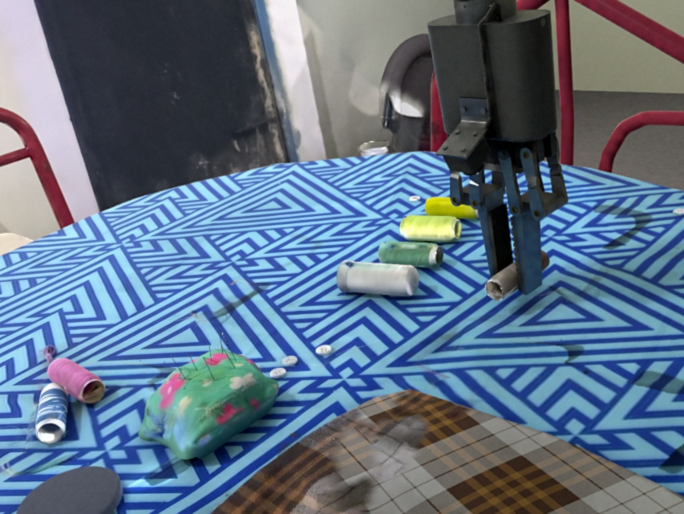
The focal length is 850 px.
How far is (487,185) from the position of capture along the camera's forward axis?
0.654 meters

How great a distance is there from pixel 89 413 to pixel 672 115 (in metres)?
0.709

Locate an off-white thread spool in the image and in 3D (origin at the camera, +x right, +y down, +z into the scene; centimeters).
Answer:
(369, 279), at (2.3, 1.9, 71.2)

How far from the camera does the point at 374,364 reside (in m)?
0.622

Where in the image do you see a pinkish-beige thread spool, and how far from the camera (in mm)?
(504,279), 641 mm

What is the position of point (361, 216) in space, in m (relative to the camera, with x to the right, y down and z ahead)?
(0.020, -0.043, 0.906)

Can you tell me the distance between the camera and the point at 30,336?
0.776 meters

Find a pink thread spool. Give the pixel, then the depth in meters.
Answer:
(59, 373), 0.657 meters

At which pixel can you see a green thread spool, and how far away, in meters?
(411,254), 0.750 meters

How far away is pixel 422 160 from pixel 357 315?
0.395 metres

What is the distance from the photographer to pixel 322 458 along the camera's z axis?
51.4cm

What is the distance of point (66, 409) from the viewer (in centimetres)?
62.5

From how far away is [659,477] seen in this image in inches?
18.06

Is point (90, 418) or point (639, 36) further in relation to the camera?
point (639, 36)

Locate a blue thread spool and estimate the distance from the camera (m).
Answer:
(50,414), 0.601 m

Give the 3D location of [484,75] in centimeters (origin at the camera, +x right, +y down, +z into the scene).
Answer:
(9.6, -12.2, 57.1)

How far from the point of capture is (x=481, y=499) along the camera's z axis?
455 mm

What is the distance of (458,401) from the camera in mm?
559

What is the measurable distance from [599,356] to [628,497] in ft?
0.499

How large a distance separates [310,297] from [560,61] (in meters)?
0.506

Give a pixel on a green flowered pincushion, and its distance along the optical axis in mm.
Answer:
[185,421], 549 mm

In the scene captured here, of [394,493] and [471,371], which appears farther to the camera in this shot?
[471,371]

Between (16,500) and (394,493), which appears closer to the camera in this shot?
(394,493)
